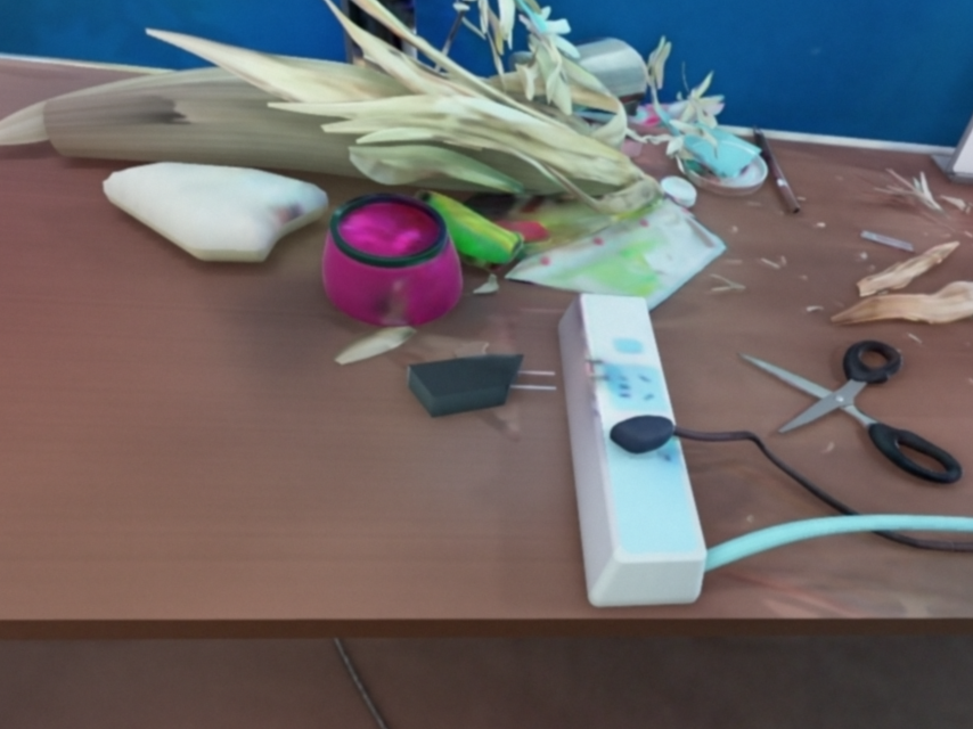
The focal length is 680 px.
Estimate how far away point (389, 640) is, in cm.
101.1
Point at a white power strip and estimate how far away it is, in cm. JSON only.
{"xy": [635, 566], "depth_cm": 32.4}
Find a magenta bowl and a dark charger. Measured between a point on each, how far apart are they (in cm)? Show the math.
Magenta bowl: pixel (391, 250), depth ≈ 42.8 cm
Dark charger: pixel (452, 385), depth ≈ 39.7 cm
Offset across the image ≈ 9.2 cm
Depth offset = 42.8 − 39.7 = 3.1 cm
Straight-line distance = √(offset across the image² + depth offset²) = √(9.2² + 3.1²) = 9.7 cm
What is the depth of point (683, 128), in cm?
58.5
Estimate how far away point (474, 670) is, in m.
1.00
